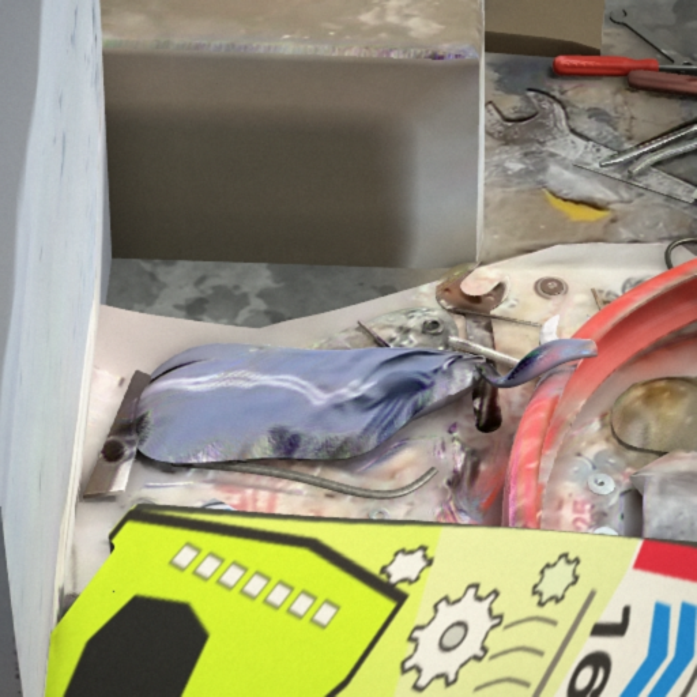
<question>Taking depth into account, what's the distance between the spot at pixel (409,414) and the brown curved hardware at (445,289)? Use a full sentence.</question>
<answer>A string stretched from the spot at pixel (409,414) to the brown curved hardware at (445,289) would measure 0.15 m.</answer>
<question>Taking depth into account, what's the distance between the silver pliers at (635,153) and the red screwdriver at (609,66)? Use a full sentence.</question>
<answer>A string stretched from the silver pliers at (635,153) to the red screwdriver at (609,66) would measure 0.10 m.</answer>
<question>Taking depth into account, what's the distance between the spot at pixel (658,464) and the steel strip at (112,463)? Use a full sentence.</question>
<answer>A string stretched from the spot at pixel (658,464) to the steel strip at (112,463) would measure 0.39 m.</answer>
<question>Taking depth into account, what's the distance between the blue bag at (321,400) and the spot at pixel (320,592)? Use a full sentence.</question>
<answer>A string stretched from the blue bag at (321,400) to the spot at pixel (320,592) would measure 0.21 m.</answer>
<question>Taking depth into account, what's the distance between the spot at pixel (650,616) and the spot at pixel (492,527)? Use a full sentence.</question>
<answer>A string stretched from the spot at pixel (650,616) to the spot at pixel (492,527) would measure 0.12 m.</answer>
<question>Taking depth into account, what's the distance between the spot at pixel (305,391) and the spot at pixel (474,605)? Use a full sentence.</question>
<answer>A string stretched from the spot at pixel (305,391) to the spot at pixel (474,605) would measure 0.26 m.</answer>
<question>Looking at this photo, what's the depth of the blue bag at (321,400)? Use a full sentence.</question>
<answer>In this image, the depth of the blue bag at (321,400) is roughly 1.86 m.</answer>
